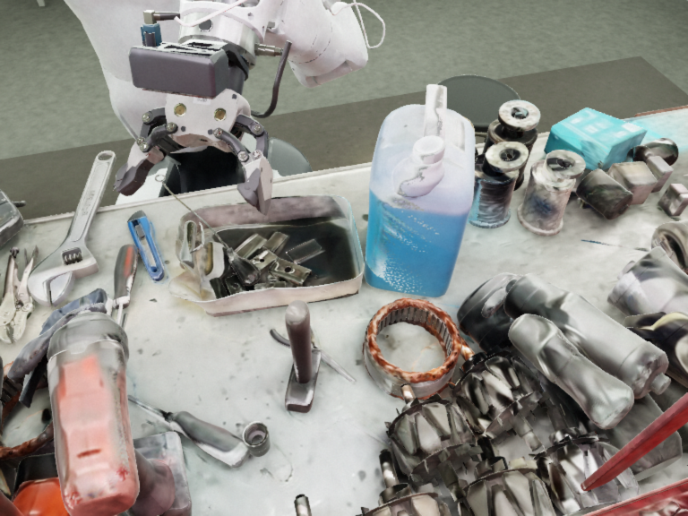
measured depth of the point at (6, 240): 783 mm
measured depth of the blue utility knife at pixel (149, 252): 796 mm
measured depth of the point at (286, 339): 704 mm
measured depth of the point at (679, 478): 602 mm
measured depth of the point at (11, 405): 636 mm
measured depth of the point at (33, 289): 728 mm
distance from the blue utility knife at pixel (149, 252) to the point at (679, 478): 765 mm
est. distance the point at (6, 240) to the point at (11, 405): 273 mm
